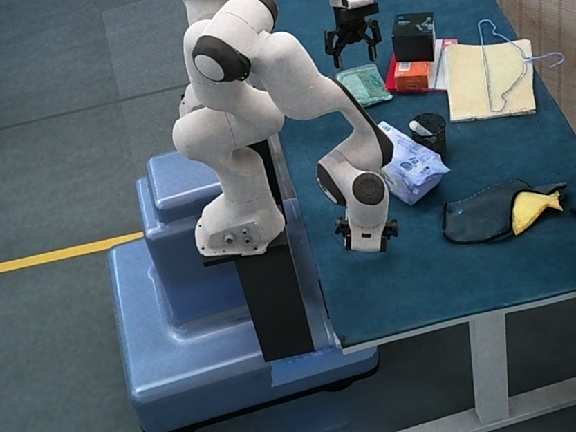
Check if the black box @ (421,37) is closer to camera than pixel (551,258).
Options: No | Yes
Answer:
No
Which is at less depth: pixel (386,189) or pixel (229,345)?
Options: pixel (229,345) | pixel (386,189)
Answer:
pixel (386,189)
Compute the depth of the orange box @ (408,80) in camera coordinates.
Options: 4.42m | 2.89m
Answer:
2.89m
How far away from the viewer does pixel (487,214) sit?
Options: 2.56m | 4.09m | 1.60m
Answer:
2.56m
Tell me the distance between the camera and pixel (242,406).
Options: 6.05m | 3.04m
Answer:
3.04m
From where this photo was taken, how far away is pixel (288,292)?
Options: 2.74m | 1.57m
Answer:
2.74m
